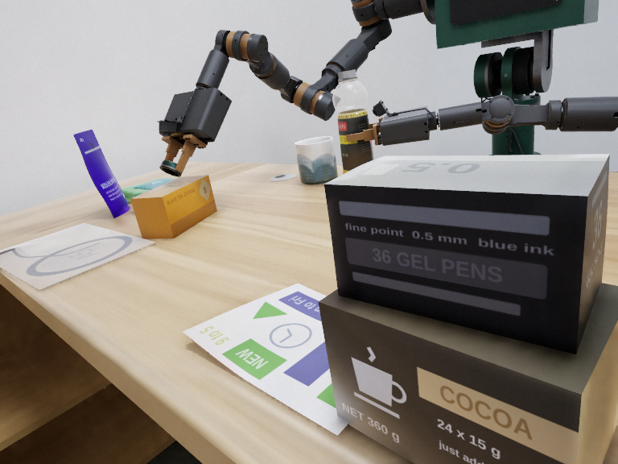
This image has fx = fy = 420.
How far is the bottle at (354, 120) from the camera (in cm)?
84.0
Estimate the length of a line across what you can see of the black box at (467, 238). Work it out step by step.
Actual size ≈ 10.1 cm
Endpoints: (467, 155), (467, 327)
Apparent size = 327 - 155 = 172 px
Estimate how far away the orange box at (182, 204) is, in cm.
83.5
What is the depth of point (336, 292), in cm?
28.4
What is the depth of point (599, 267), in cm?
23.0
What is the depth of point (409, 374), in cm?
23.9
